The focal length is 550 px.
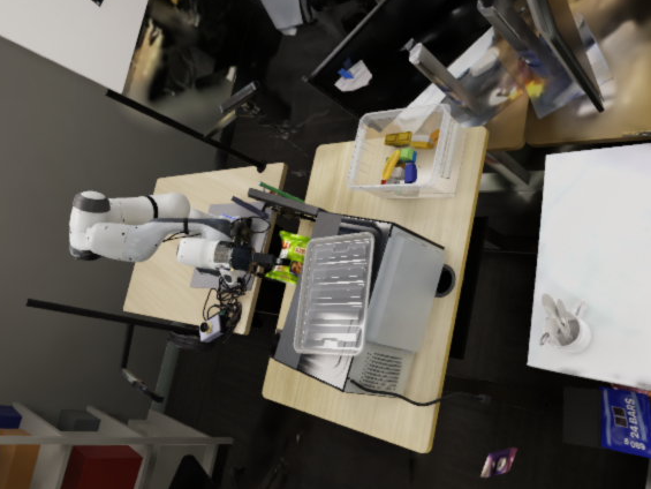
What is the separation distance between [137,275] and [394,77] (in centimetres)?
181.2

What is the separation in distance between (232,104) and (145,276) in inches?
49.57

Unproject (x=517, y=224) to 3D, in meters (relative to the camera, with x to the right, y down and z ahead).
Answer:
(0.834, -0.087, 2.376)

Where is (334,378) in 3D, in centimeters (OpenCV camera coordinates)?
(2.3, 32.7, 134.3)

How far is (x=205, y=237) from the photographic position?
172.0 cm

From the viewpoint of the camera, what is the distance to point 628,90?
1474mm

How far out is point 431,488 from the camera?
91.48 inches

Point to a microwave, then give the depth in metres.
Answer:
(383, 363), 1.407 metres

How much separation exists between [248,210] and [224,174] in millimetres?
316

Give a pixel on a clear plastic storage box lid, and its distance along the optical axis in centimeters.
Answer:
[342, 308], 138.2 centimeters

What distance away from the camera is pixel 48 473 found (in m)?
2.63

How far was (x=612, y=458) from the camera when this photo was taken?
6.227ft

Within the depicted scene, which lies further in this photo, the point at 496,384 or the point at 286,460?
the point at 286,460

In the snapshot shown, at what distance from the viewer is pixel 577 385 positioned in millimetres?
2038

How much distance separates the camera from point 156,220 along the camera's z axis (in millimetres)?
1690

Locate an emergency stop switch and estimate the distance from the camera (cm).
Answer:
(218, 322), 217.0 cm

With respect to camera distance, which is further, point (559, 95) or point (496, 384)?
point (496, 384)

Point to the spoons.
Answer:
[545,300]

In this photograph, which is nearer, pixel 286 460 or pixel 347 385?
pixel 347 385

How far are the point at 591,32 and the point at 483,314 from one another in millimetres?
1211

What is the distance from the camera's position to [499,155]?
7.056 ft
